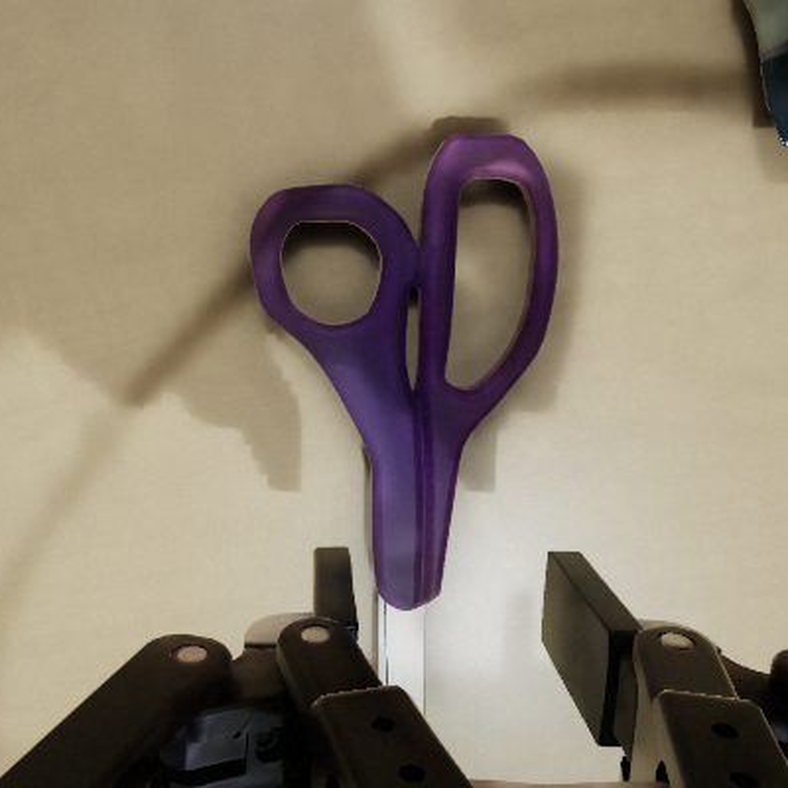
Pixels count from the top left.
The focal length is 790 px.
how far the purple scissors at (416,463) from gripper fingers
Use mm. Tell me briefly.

Something like 34 millimetres.

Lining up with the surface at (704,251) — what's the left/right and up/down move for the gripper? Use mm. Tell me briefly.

Jog 67 millimetres to the right and 71 millimetres up.

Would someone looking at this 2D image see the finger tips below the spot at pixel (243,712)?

No.

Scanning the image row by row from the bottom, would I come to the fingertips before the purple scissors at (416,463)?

Yes.

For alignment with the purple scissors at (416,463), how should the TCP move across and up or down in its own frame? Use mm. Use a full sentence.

Move the gripper 3 millimetres to the left and 20 millimetres up.

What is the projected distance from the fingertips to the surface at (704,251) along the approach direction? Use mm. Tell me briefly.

About 36 millimetres.

